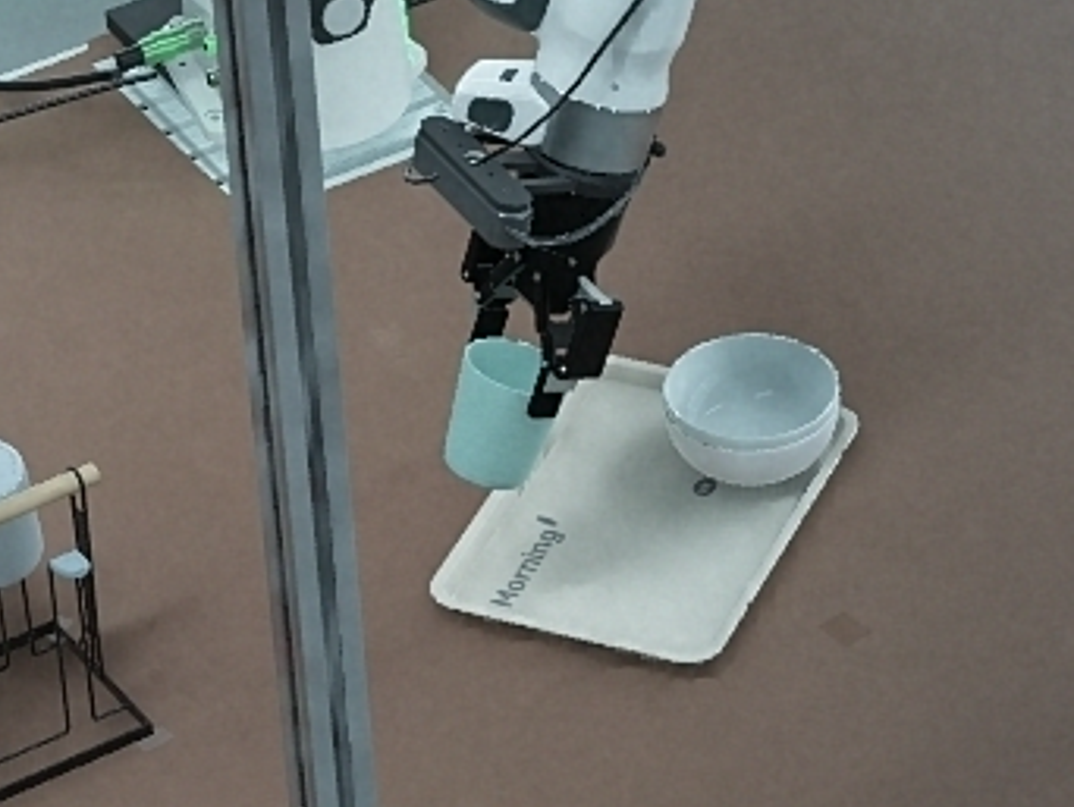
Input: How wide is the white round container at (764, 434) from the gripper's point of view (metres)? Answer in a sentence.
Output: For the white round container at (764, 434), the width is 0.12 m.
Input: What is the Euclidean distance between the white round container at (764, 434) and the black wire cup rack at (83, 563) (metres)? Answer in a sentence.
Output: As the crow flies, the white round container at (764, 434) to the black wire cup rack at (83, 563) is 0.55 m.
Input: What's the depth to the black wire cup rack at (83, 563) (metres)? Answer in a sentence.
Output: The black wire cup rack at (83, 563) has a depth from the camera of 4.10 m.
